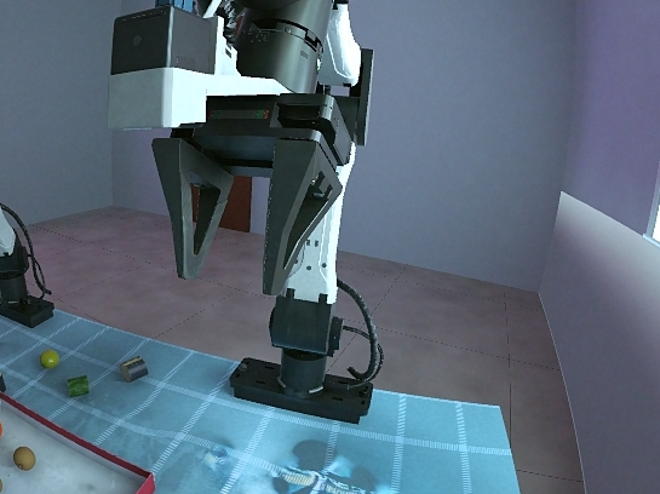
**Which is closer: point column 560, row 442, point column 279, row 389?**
Closer: point column 279, row 389

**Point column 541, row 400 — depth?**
Roughly 149 cm from the viewpoint.

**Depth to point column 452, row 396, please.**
I'd estimate 151 cm.

